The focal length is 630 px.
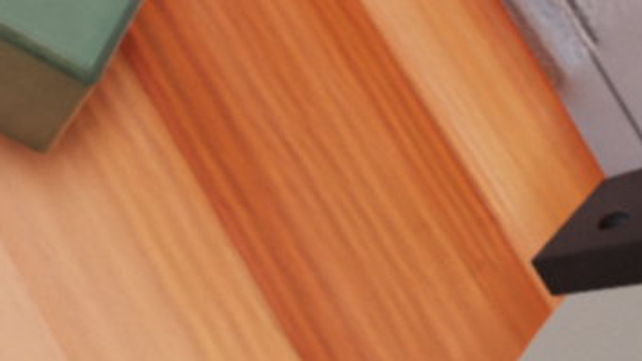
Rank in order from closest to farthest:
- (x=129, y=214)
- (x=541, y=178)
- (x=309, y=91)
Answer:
(x=129, y=214), (x=309, y=91), (x=541, y=178)

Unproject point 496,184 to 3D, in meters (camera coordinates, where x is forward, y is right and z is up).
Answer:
(0.150, 0.039, 0.000)

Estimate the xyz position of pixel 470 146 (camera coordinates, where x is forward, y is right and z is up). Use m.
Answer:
(0.149, 0.034, 0.008)

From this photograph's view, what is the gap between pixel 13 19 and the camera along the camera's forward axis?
0.218 ft

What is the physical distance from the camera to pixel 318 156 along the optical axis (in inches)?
4.85

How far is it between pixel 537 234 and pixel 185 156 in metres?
0.09

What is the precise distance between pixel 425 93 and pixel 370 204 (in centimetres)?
3.3

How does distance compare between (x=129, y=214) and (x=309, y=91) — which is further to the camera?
(x=309, y=91)

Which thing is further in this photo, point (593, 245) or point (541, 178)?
point (541, 178)

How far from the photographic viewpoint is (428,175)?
0.14 m

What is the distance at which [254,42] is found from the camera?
0.12m

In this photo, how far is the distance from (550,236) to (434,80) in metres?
0.04

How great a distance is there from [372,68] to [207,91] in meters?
0.04

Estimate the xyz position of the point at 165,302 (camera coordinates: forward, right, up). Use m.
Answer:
(0.099, -0.024, -0.018)

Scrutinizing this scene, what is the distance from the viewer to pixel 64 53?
0.226ft

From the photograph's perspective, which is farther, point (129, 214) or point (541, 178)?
point (541, 178)

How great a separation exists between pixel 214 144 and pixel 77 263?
0.103 feet

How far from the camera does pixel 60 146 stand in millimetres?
95

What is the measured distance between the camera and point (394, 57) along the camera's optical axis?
143 mm

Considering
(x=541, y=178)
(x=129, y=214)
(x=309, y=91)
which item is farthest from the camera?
(x=541, y=178)

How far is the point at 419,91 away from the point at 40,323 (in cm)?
9.2

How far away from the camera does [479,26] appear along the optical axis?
16.4cm

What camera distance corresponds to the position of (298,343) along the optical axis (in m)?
0.11
